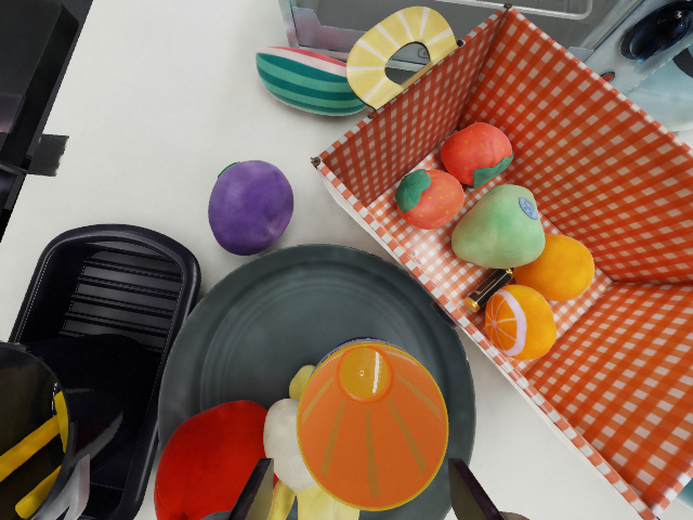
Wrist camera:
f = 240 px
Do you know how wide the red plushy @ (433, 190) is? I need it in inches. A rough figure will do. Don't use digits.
two inches
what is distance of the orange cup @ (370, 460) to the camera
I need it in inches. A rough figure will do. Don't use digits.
six inches
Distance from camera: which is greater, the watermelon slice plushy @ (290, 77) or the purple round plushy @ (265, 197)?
the watermelon slice plushy
